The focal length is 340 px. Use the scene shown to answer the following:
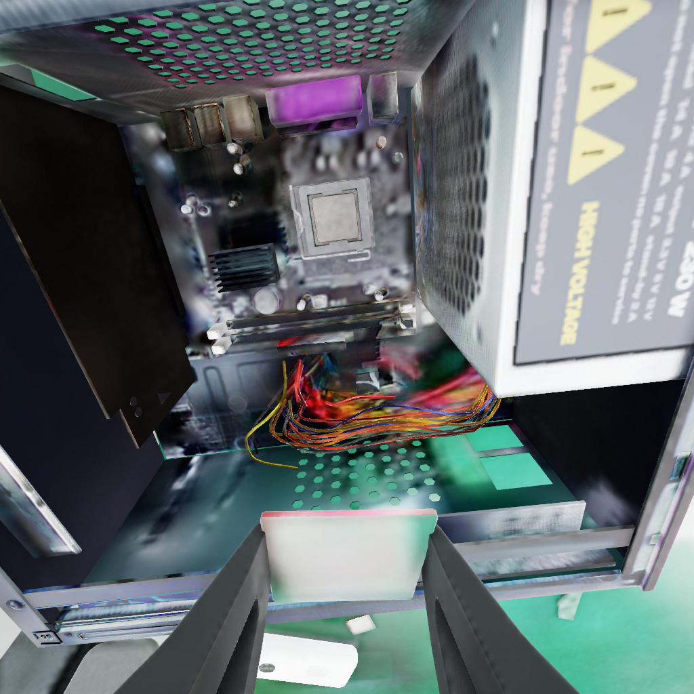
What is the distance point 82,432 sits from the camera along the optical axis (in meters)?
0.242

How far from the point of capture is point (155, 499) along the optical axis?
0.289 metres

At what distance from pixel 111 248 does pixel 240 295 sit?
0.287ft

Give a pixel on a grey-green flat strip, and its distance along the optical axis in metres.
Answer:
(566, 605), 0.472 metres

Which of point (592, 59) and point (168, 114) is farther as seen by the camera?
point (168, 114)

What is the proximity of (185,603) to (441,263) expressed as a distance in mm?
240

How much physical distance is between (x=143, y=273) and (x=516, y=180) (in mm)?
219

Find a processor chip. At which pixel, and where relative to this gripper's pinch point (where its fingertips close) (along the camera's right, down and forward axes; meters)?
(329, 223), offset (-0.013, -0.137, 0.151)

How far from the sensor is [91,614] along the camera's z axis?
0.191m

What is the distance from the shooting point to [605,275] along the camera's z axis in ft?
0.386

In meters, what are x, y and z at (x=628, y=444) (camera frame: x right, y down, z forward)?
(0.154, 0.053, 0.186)

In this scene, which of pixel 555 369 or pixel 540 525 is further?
pixel 540 525

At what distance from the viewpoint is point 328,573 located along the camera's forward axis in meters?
0.086

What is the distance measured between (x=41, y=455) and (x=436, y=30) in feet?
1.021

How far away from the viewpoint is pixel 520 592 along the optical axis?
18.5 centimetres

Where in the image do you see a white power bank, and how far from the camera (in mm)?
[334,663], 476 mm

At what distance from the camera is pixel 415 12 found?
131 millimetres

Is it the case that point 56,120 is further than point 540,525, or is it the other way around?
point 540,525

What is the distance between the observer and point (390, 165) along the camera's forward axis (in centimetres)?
22.9

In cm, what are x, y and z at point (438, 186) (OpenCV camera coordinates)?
(5.0, -8.7, 18.4)
